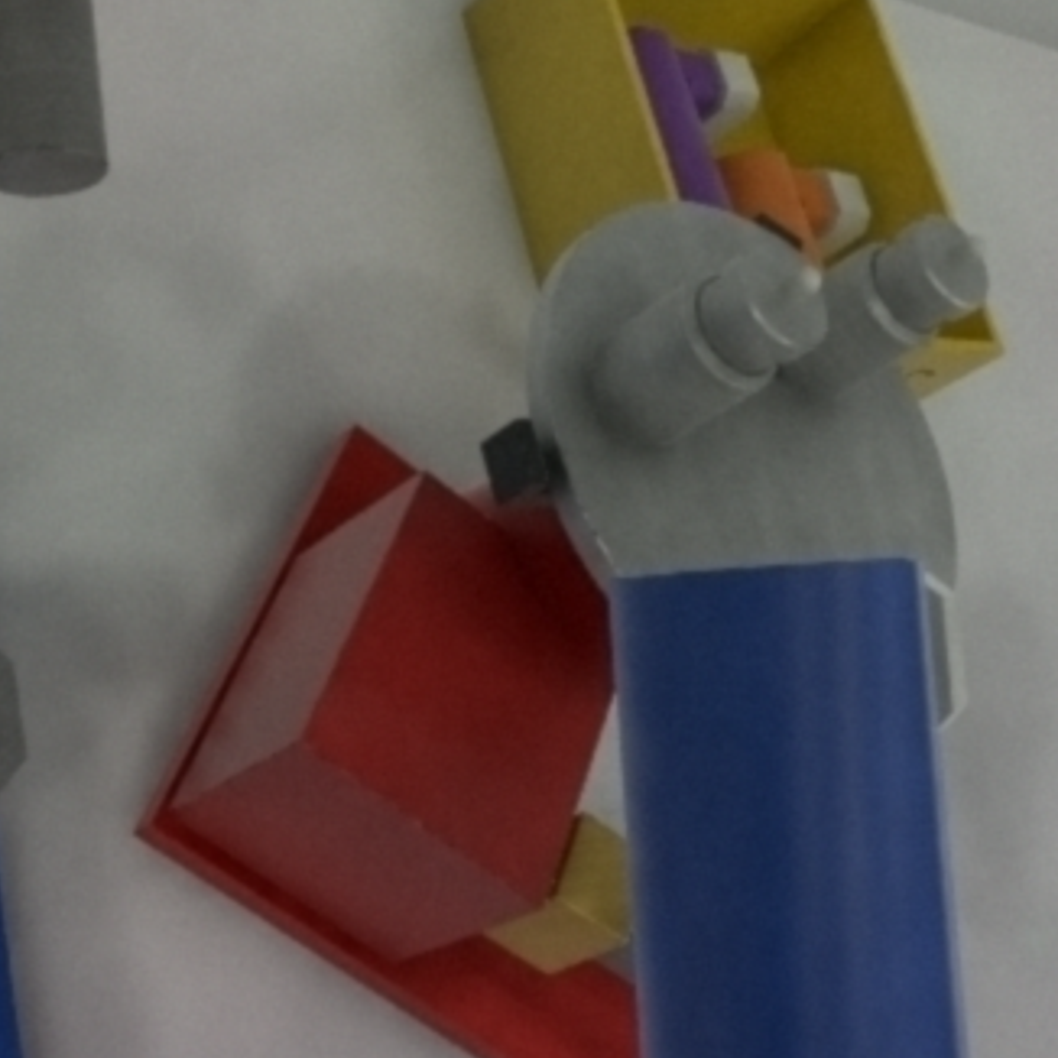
Determine whether the canister at x=679, y=384 is narrower than 3.5 cm. (Y/N) Answer: Y.
Looking at this photo, what's the depth of the canister at x=679, y=384? Answer: 30.0 cm.
